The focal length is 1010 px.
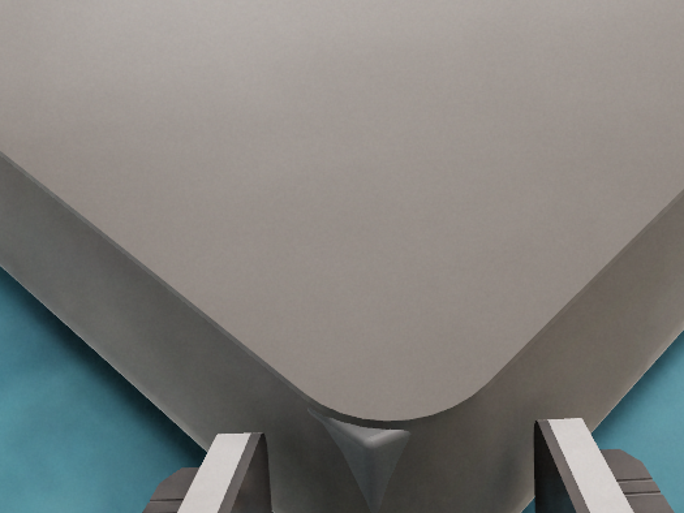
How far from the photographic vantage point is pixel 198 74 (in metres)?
0.199

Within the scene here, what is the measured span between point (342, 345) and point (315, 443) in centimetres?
1.5

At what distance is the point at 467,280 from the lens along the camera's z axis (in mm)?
156

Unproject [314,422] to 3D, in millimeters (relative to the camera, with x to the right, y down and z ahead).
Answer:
(-4, 24, 146)

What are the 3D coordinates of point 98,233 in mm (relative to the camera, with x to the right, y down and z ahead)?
(-41, -4, 172)

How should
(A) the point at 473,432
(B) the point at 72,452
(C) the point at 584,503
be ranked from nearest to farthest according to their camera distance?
(C) the point at 584,503, (A) the point at 473,432, (B) the point at 72,452

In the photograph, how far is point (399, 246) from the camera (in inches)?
6.37

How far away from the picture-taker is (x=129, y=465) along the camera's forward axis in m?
0.195

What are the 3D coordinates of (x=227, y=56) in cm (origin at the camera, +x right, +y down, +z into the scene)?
(-2.3, -4.0, 20.3)

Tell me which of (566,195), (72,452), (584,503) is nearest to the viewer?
(584,503)

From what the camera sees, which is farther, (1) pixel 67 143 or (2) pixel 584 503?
(1) pixel 67 143

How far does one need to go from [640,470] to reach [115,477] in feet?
0.332

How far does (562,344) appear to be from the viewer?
0.155 meters

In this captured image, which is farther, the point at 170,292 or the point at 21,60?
the point at 21,60

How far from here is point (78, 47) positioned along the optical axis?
20.9 centimetres

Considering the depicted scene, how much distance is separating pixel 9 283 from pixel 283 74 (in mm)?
82

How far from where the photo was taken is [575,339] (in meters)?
0.158

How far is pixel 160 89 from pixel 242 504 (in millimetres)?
93

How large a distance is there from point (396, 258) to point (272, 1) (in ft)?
0.268

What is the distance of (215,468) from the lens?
139 millimetres

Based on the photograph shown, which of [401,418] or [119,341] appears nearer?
[401,418]

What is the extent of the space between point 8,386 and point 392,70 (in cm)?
10.1

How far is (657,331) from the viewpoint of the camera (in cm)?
18.1
